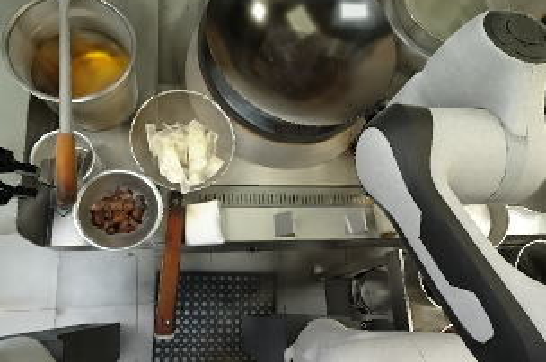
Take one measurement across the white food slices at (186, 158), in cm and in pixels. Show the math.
Physical size: about 15.8 cm
Endpoints: (180, 123), (192, 186)
Apparent size = sqrt((192 - 180)^2 + (186 - 123)^2) = 64 px
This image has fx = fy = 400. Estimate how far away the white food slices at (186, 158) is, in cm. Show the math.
Distance = focal length * physical size / apparent size = 400 * 15.8 / 64 = 98.8 cm
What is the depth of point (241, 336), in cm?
163.0
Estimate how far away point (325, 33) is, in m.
1.01
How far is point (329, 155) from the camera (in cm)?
105.7
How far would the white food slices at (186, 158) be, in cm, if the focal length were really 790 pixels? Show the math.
Distance = focal length * physical size / apparent size = 790 * 15.8 / 64 = 195.0 cm
